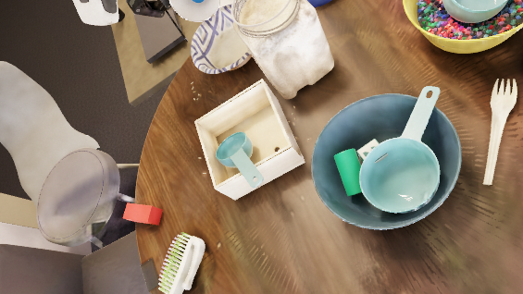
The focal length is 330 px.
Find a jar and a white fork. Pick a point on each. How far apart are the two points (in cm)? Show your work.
Jar: at (286, 46), depth ≈ 45.7 cm
White fork: at (501, 104), depth ≈ 41.8 cm
Offset across the image ≈ 28.2 cm
Depth offset = 45.7 − 41.8 = 3.9 cm
Distance = √(offset across the image² + depth offset²) = √(28.2² + 3.9²) = 28.5 cm
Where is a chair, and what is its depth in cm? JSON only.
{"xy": [64, 213], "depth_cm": 164.5}
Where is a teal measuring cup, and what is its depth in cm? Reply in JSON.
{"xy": [407, 185], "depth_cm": 43.9}
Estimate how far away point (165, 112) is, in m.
0.66
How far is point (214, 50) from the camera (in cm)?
65.4
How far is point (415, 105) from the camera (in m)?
0.40
